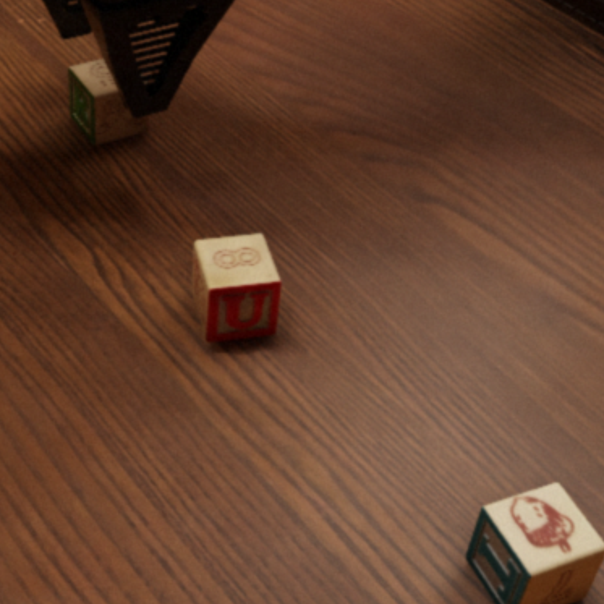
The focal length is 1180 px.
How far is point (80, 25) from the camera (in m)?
0.594
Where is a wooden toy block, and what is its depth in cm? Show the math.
Position in the image: (530, 556)
Opposite edges: (476, 573), (593, 530)
Apparent size = sqrt((593 - 476)**2 + (573 - 530)**2) = 125 px
Physical size ~ 4.3 cm
Distance = focal length * physical size / apparent size = 1180 * 4.3 / 125 = 40.6 cm
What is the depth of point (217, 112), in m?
0.607
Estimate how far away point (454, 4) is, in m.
0.708
